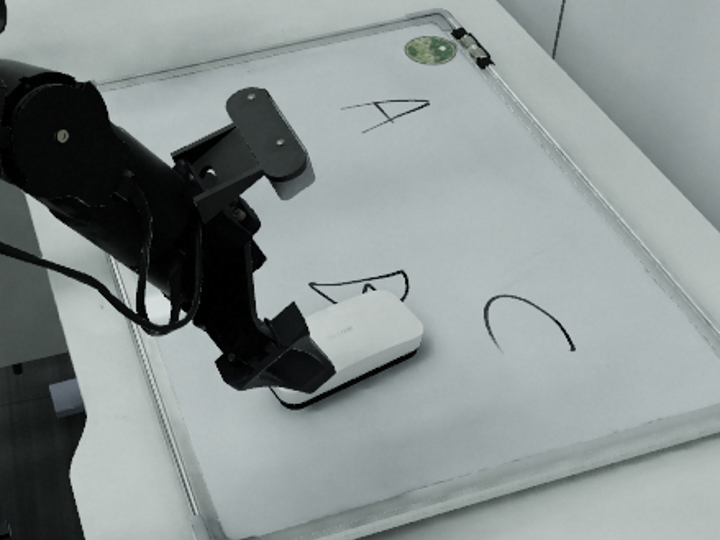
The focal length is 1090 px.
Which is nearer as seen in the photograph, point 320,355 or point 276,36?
point 320,355

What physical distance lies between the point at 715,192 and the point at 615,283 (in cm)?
18.0

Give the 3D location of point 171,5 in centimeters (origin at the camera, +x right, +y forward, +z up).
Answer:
(-22.0, 126.5, 30.8)

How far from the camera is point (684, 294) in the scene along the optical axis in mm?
923

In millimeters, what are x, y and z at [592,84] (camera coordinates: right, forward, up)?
(240, 1191, 193)

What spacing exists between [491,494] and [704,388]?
0.193 meters

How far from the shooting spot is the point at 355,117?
1091mm

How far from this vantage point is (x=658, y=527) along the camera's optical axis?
78.1 cm

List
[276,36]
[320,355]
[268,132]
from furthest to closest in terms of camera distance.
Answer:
1. [276,36]
2. [320,355]
3. [268,132]

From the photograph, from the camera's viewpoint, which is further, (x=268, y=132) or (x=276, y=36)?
(x=276, y=36)

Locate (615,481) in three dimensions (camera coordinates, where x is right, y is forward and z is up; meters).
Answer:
(0.181, 0.807, -0.152)

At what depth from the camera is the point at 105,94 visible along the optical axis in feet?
3.641

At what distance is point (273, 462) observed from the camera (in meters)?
0.786

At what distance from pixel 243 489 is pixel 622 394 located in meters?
0.295

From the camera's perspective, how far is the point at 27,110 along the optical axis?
1.552 feet

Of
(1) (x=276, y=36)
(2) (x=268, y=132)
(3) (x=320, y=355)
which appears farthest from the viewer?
(1) (x=276, y=36)

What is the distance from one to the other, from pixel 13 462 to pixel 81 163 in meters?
1.305

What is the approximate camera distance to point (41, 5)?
1.261 meters

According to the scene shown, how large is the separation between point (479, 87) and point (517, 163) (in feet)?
0.406

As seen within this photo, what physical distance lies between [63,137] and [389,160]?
0.579 m

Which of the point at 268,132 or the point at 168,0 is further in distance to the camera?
the point at 168,0

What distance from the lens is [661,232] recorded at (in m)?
1.004

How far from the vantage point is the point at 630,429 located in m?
0.823
